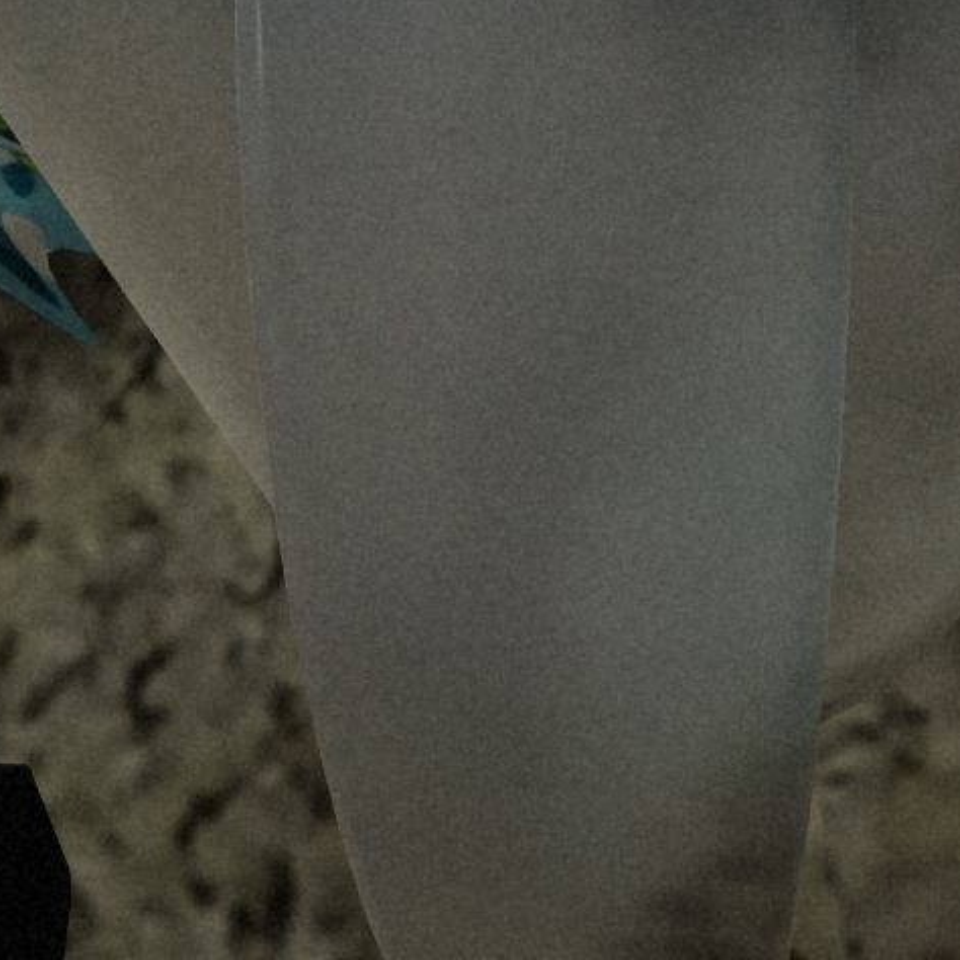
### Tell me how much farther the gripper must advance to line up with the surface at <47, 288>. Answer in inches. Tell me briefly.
That'd be 6.9 in.

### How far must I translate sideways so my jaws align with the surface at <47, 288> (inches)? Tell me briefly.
It's 3.8 in left.

